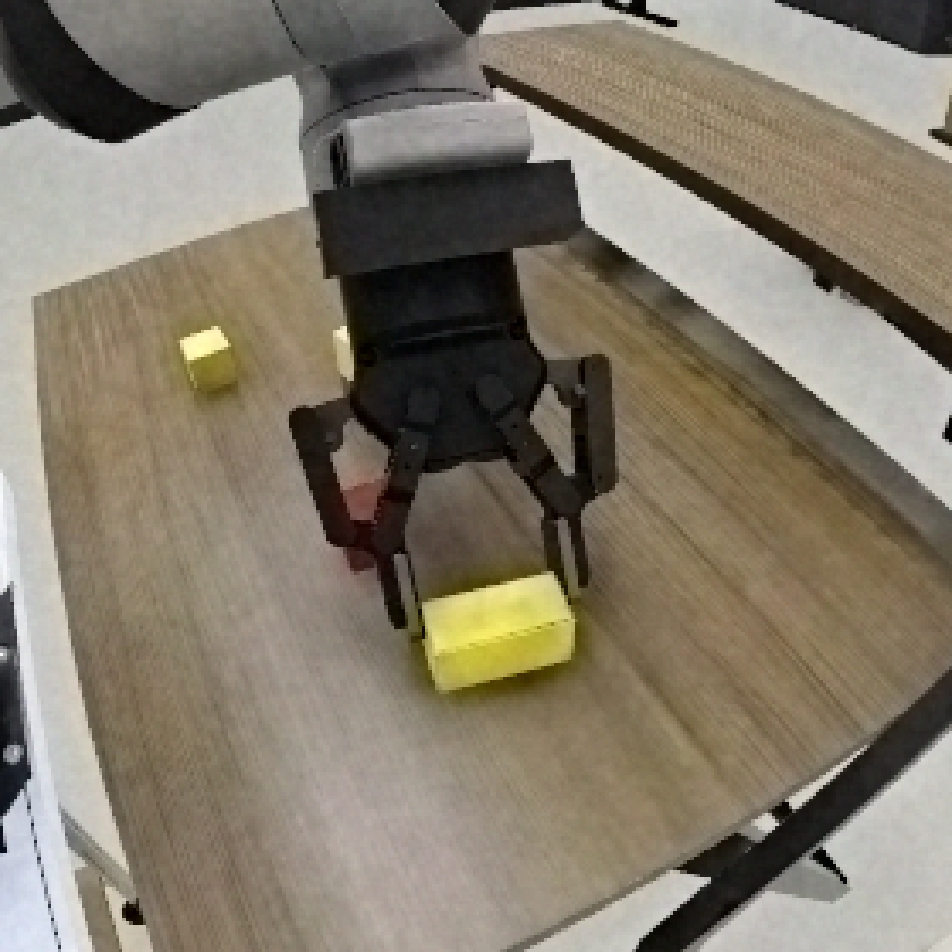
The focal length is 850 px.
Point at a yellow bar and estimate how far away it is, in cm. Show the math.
Location: (477, 637)
Edges: (425, 649), (573, 612)
Size in the image = √((573 - 425)² + (649 - 612)²) = 153 px
Real size ≈ 6.4 cm
Depth = focal length × real size / size in the image = 850 × 6.4 / 153 = 35.6 cm
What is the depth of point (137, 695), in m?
0.37
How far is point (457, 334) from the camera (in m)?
0.34
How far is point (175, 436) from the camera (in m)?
0.50
